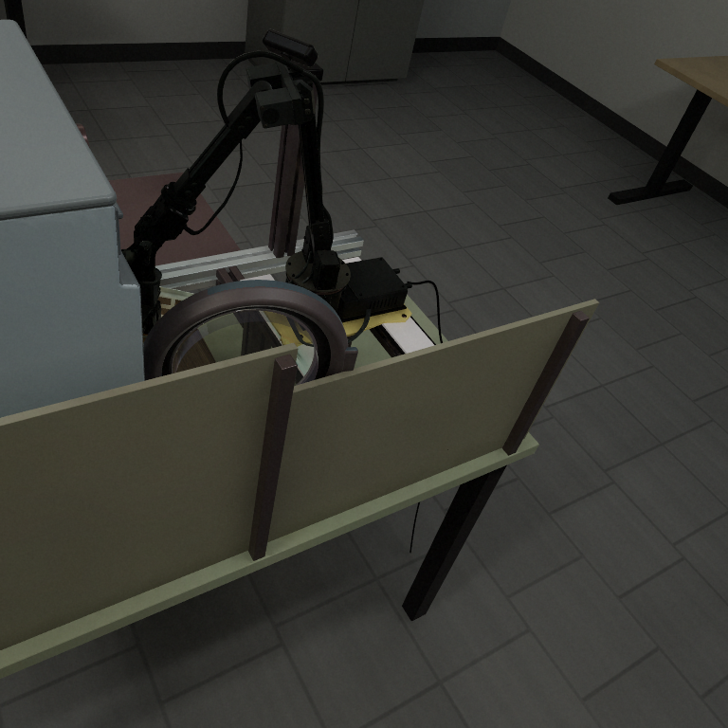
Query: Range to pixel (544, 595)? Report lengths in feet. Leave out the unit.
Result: 6.3
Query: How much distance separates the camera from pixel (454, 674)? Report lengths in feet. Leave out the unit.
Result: 5.6
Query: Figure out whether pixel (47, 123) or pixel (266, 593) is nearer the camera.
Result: pixel (47, 123)
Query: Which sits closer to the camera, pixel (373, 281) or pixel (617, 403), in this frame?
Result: pixel (373, 281)
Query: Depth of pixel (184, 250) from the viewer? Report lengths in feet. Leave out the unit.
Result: 5.0
